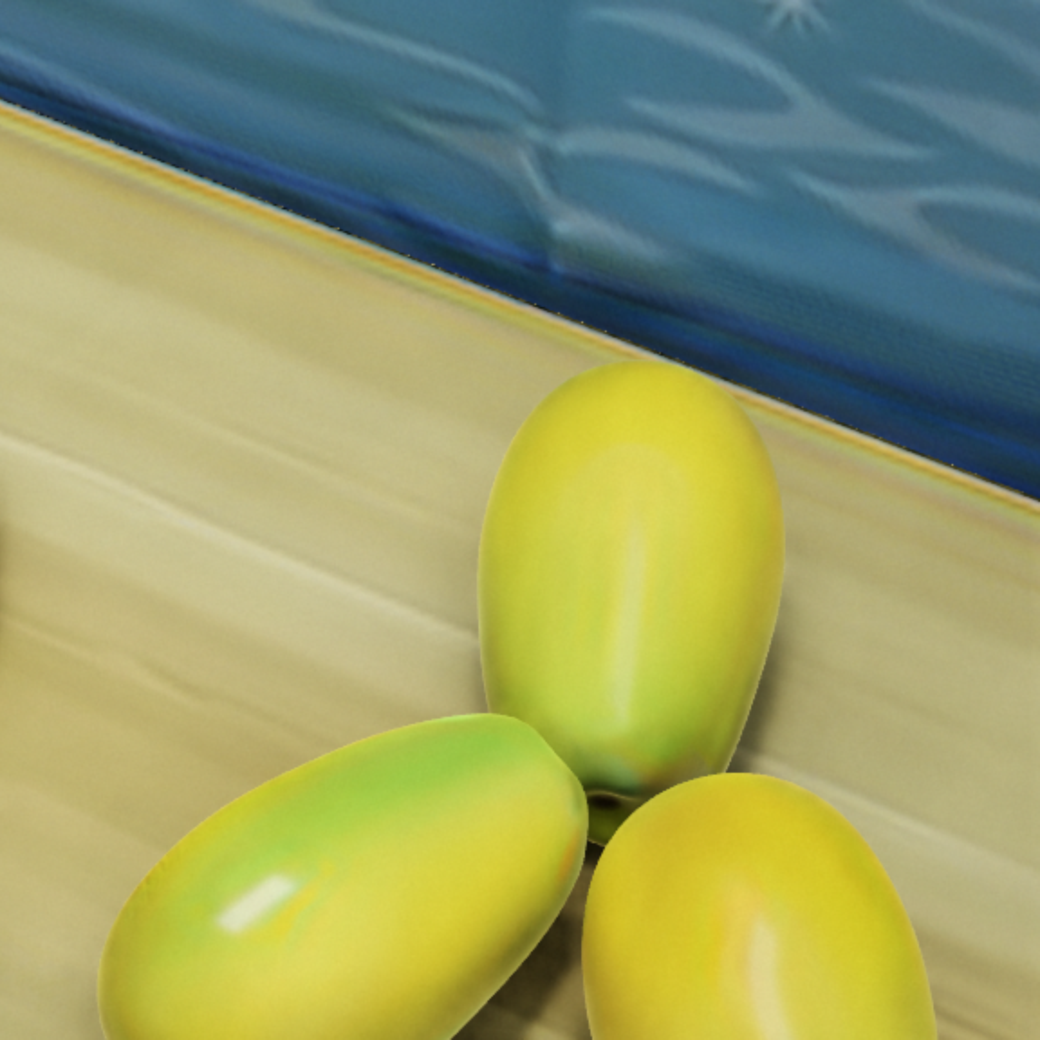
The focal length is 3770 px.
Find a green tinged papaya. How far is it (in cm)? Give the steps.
Pixel: (450, 827)
Opposite edges: (144, 876), (577, 876)
Apparent size = 577 - 144 = 433 px
True size ≈ 9.2 cm
Depth = focal length · true size / apparent size = 3770 · 9.2 / 433 = 80.1 cm
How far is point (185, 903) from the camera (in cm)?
74.5
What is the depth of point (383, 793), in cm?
76.1
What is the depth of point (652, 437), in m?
0.825
